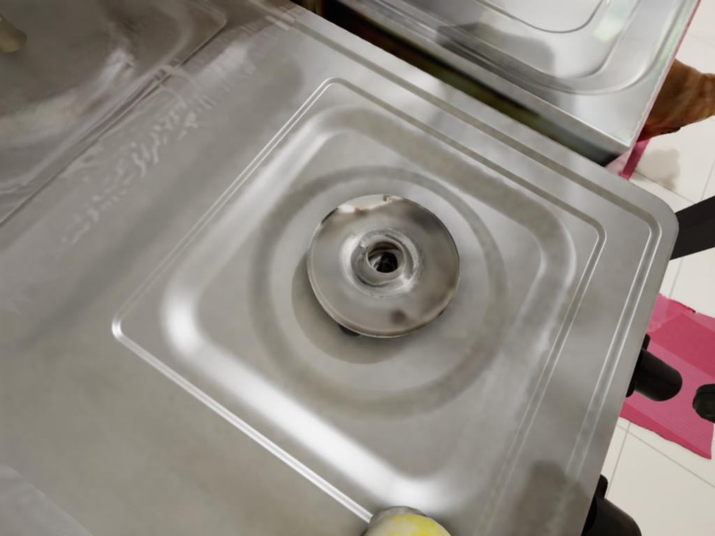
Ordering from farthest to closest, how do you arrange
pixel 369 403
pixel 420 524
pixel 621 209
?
pixel 621 209 > pixel 369 403 > pixel 420 524

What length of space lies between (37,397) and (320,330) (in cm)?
12.2

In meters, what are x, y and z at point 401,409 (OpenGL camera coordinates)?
(0.020, -0.065, -0.138)

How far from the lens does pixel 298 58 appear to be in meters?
0.185

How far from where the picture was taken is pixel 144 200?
157mm

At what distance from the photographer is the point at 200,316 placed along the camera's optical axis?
146mm

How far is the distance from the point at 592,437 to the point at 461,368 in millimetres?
61

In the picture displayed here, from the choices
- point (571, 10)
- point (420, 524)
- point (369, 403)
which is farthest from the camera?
point (571, 10)

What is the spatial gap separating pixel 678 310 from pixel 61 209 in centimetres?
156.1

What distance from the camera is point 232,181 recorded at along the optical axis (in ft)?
0.521

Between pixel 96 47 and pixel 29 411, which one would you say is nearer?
pixel 29 411

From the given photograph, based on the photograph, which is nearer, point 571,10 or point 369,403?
point 369,403

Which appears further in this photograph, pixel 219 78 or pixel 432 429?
pixel 219 78

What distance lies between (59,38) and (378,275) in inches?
9.42

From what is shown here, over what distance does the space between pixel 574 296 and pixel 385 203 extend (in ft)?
0.354

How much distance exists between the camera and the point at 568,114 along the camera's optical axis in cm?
18.8

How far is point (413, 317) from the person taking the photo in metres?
0.128

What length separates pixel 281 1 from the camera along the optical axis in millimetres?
195

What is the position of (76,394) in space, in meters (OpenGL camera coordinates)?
(-0.120, -0.054, -0.129)

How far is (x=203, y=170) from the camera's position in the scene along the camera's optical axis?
162mm

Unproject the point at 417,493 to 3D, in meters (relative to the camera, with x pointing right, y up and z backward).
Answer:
(0.025, -0.096, -0.129)

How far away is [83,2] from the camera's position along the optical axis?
0.190m

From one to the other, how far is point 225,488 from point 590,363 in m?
0.171
